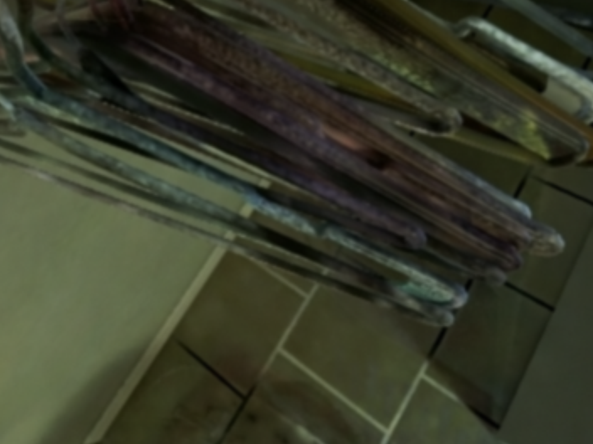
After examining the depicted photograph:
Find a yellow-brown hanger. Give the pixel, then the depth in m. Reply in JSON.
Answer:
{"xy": [448, 81], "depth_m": 0.239}

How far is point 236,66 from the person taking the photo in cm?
20.8

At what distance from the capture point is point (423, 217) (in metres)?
0.240

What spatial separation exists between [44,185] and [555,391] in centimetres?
101.9

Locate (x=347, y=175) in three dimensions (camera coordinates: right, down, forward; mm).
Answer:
(20, -26, 226)

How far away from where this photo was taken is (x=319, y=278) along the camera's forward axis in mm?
303

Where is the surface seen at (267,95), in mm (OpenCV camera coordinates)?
(-17, -65, 213)

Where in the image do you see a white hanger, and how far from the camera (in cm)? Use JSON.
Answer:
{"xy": [587, 105], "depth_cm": 26.6}

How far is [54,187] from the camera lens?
0.523 m

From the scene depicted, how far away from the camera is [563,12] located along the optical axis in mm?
321

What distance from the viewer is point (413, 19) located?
23.6 cm

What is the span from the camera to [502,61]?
10.69 inches

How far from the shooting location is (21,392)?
2.389 feet
